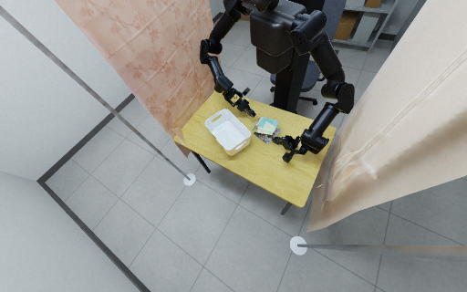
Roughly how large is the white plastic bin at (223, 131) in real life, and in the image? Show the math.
Physical size ≈ 32.3 cm
Opposite edges: (212, 115), (244, 147)
Apparent size = √((244 - 212)² + (147 - 115)²) = 45 px
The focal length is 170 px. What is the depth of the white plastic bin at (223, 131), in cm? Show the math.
Distance from the camera = focal length × physical size / apparent size = 170 × 32.3 / 45 = 122.0 cm
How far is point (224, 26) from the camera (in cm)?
102.2
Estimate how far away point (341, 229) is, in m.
1.481
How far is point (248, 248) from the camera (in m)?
1.508
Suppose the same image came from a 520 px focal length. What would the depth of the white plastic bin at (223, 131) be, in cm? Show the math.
Distance from the camera = focal length × physical size / apparent size = 520 × 32.3 / 45 = 373.2 cm
